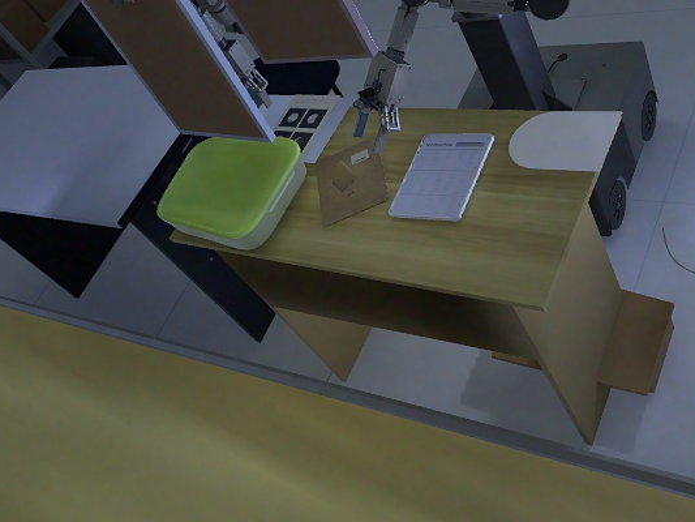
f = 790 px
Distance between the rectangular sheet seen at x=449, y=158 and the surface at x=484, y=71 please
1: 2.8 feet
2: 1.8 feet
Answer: 2: 1.8 feet
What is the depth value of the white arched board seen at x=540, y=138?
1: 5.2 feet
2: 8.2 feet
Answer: 1: 5.2 feet
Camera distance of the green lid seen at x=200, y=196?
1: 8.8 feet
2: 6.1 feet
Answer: 2: 6.1 feet
